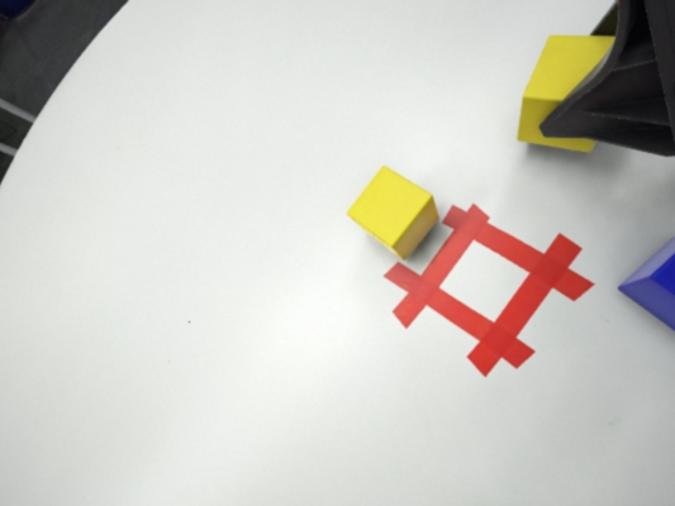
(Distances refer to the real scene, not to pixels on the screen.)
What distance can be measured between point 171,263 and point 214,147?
154 millimetres

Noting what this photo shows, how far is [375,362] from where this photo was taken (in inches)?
10.60

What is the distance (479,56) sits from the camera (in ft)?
0.977

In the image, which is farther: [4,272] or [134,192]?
[4,272]

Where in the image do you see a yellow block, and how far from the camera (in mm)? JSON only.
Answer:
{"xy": [399, 225], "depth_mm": 236}

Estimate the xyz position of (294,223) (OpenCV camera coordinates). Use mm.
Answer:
(-44, -31, 334)

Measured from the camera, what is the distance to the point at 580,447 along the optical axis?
0.674ft

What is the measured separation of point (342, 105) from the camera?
34.6 cm

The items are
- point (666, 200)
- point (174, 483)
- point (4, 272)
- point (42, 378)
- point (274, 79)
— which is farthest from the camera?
point (4, 272)

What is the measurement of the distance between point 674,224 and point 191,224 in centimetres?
44.4

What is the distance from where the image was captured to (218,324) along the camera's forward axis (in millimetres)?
342

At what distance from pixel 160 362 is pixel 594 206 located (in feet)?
1.432

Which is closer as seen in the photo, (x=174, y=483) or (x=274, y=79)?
(x=174, y=483)

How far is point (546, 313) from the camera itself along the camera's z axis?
0.230m

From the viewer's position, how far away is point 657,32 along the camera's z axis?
0.118 metres

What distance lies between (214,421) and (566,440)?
295mm

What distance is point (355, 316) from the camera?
11.24 inches

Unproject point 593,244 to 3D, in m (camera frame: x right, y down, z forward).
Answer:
(0.186, -0.006, 0.228)
